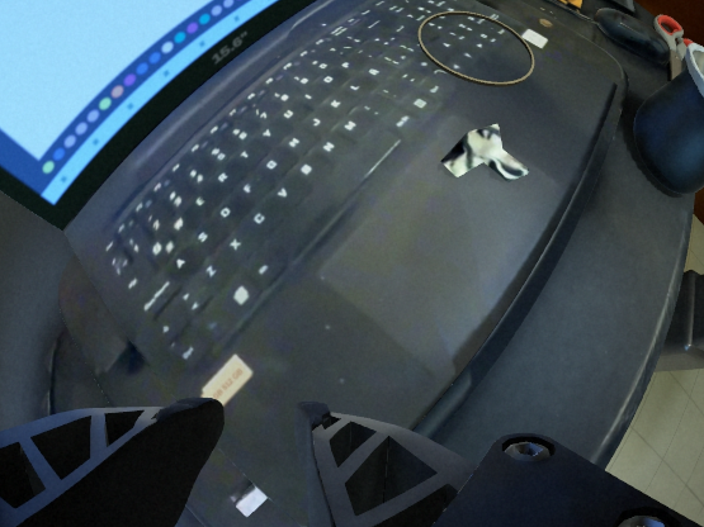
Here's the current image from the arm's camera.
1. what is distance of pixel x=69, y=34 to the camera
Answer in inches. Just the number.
4.6
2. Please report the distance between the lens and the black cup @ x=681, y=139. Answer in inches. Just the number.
6.2
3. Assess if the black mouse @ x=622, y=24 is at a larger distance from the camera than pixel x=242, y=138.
yes
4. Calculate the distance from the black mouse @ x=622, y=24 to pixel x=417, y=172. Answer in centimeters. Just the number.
32.9
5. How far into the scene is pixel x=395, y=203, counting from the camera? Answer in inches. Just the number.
6.9
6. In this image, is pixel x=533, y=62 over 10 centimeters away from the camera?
yes
